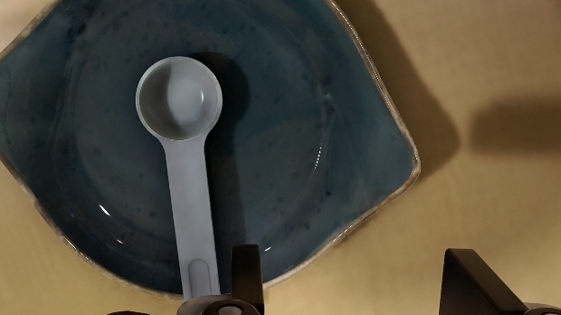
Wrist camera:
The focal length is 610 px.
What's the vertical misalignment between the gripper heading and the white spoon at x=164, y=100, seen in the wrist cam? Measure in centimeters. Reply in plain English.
2.4 cm up relative to the gripper axis.

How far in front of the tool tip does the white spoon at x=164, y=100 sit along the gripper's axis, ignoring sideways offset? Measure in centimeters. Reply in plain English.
Looks like 15.9 cm.

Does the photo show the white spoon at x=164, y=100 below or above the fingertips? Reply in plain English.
The white spoon at x=164, y=100 appears above the fingertips in the photo.

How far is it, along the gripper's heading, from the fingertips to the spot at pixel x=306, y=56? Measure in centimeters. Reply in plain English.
16.3 cm from the fingertips.

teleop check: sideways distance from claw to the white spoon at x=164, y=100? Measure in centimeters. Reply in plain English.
Probably 6.9 cm left.

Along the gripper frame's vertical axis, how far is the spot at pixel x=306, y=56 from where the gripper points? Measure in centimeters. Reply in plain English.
4.7 cm up.

